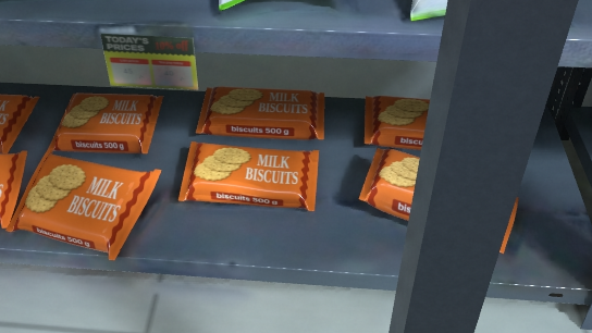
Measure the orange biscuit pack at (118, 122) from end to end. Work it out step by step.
Real size ~ 15.5 cm
Edge pixels: (61, 121), (155, 124)
Size in the image = sqrt((155 - 61)**2 + (124 - 121)**2) = 94 px
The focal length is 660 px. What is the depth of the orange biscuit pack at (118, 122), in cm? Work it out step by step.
Depth = focal length * real size / size in the image = 660 * 15.5 / 94 = 108.8 cm
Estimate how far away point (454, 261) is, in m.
0.37
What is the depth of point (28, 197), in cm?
97.5
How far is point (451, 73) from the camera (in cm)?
30.2
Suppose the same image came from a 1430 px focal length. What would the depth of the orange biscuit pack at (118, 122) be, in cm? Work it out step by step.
Depth = focal length * real size / size in the image = 1430 * 15.5 / 94 = 235.8 cm
